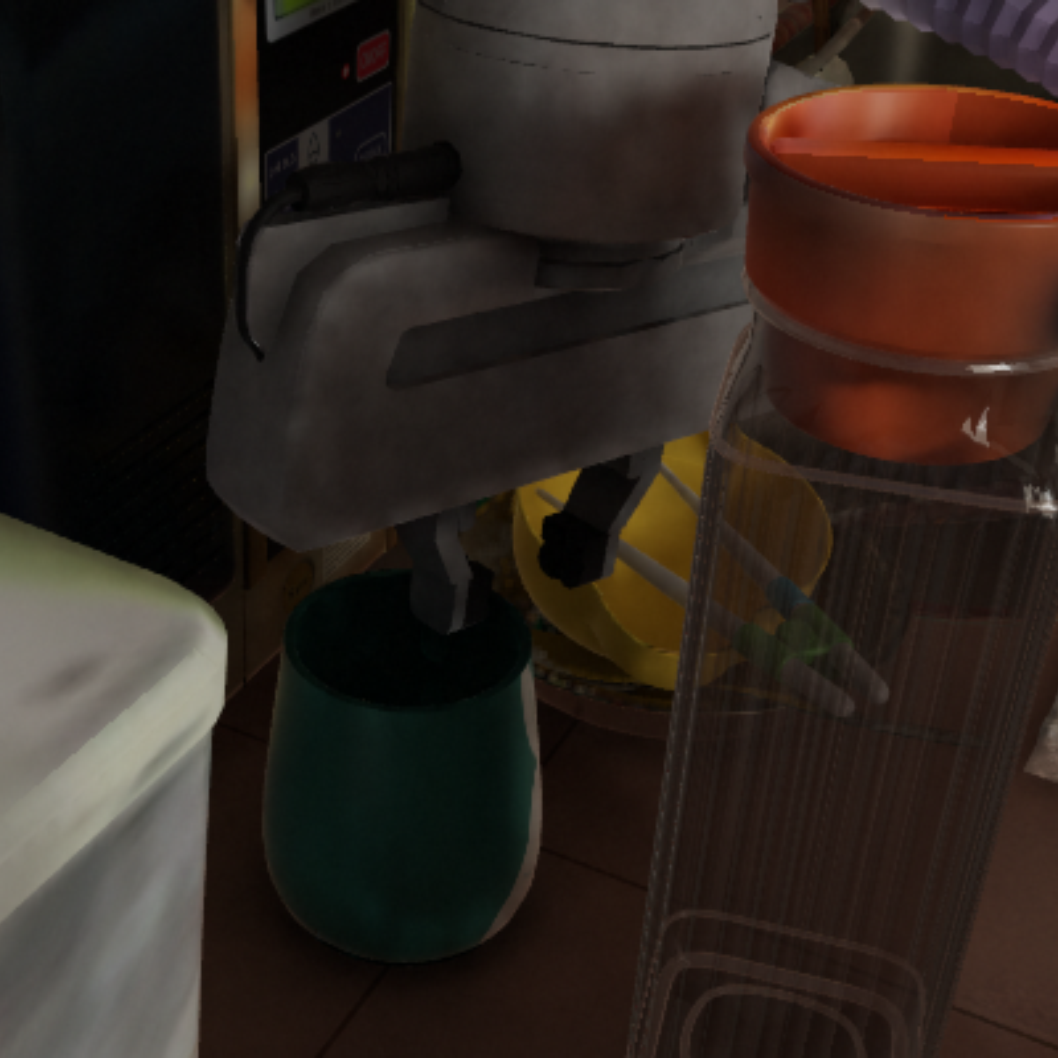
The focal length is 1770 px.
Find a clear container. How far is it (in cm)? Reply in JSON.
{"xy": [876, 678], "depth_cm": 36.0}
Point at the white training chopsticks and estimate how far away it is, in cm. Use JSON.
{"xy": [633, 559], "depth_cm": 59.4}
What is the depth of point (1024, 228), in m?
0.305
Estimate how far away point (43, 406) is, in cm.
43.4
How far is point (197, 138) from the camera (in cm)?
45.5
